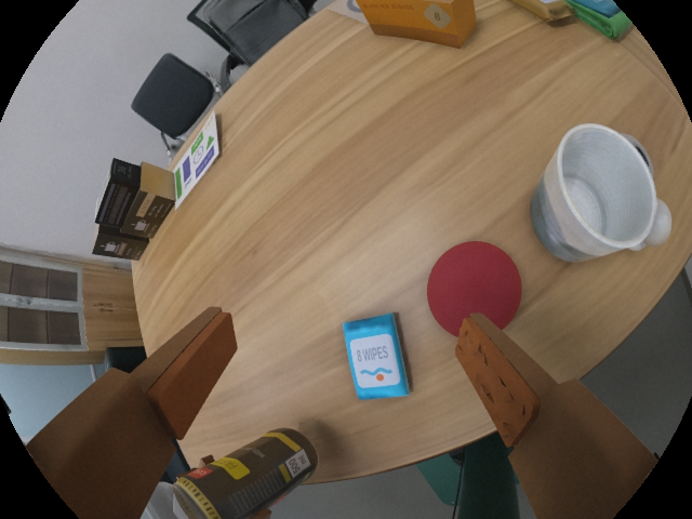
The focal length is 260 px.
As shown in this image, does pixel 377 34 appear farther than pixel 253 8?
No

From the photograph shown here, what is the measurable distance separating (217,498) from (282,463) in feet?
0.253

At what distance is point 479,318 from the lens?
0.061 m

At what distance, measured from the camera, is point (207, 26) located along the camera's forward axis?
0.675m

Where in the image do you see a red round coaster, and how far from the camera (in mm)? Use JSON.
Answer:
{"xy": [453, 290], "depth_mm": 223}

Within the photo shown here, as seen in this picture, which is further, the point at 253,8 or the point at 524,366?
the point at 253,8

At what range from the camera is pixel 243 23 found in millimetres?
661

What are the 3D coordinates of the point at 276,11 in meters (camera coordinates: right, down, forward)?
(-0.277, -0.986, 0.650)

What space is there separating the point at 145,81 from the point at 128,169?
3.452 feet

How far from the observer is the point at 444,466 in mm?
596

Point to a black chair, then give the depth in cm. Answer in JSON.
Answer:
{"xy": [183, 101], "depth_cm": 101.7}

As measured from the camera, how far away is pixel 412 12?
0.216 m

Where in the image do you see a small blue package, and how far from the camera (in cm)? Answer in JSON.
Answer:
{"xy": [381, 380], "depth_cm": 22.4}

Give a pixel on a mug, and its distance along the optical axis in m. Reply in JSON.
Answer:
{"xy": [610, 189], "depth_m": 0.133}

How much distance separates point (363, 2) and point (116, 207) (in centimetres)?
60.1

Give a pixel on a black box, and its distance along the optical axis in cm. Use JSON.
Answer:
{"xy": [115, 198], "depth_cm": 37.3}

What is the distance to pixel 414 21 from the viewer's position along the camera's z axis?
23.1cm

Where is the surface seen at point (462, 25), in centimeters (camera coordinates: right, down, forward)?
(15.1, -30.4, 20.9)

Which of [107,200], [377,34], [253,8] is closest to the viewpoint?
[377,34]

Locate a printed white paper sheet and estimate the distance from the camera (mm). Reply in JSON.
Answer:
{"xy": [194, 158], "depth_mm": 471}

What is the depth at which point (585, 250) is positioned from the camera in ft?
0.415

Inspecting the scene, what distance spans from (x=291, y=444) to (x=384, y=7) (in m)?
0.547

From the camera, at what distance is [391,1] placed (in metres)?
0.211
